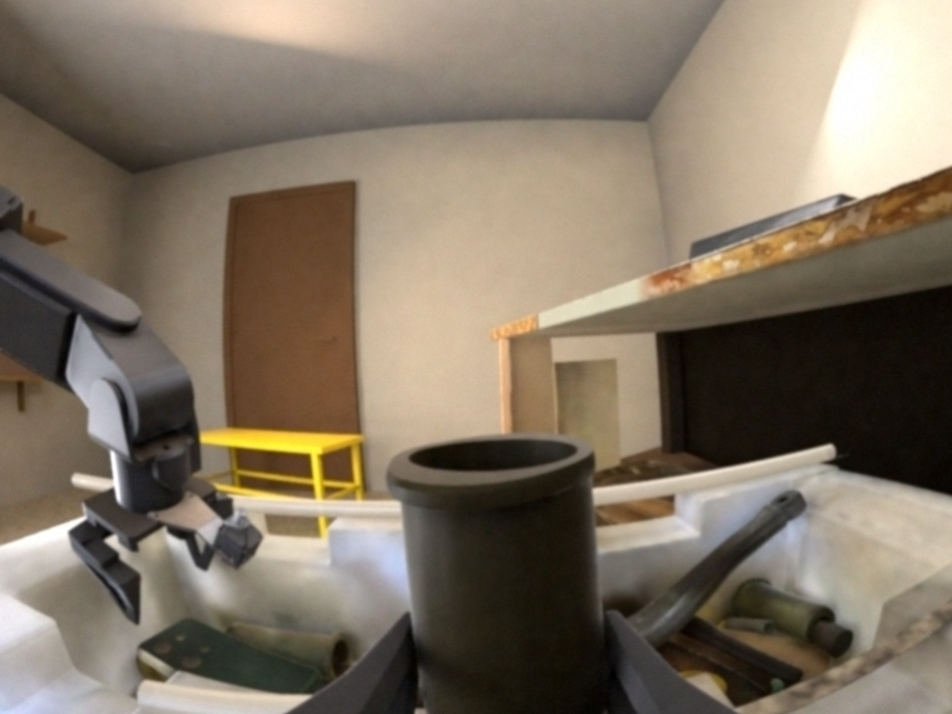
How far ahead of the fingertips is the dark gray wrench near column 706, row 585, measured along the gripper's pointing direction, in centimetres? 17.5 centimetres
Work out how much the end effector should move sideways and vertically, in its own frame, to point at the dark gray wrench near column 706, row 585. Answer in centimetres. right by 15.7 centimetres, then down by 17.5 centimetres
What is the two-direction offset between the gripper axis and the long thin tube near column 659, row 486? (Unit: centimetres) right by 13.9 centimetres, then down by 13.8 centimetres
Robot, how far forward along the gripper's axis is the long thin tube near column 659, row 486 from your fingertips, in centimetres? 27.8 centimetres
